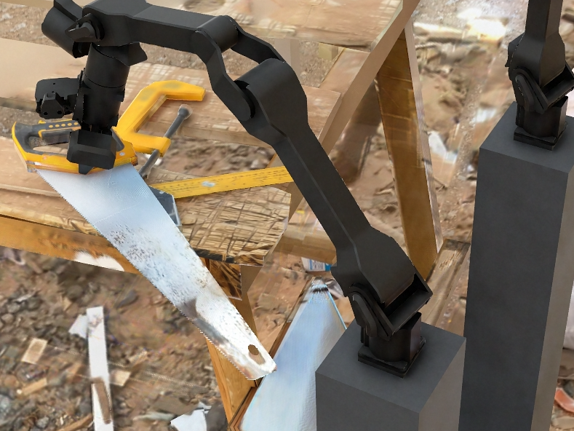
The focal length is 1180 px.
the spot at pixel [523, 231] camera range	1.84 m
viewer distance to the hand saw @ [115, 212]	1.58 m
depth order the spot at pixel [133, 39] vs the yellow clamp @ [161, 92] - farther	the yellow clamp @ [161, 92]
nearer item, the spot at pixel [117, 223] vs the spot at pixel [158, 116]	the spot at pixel [117, 223]
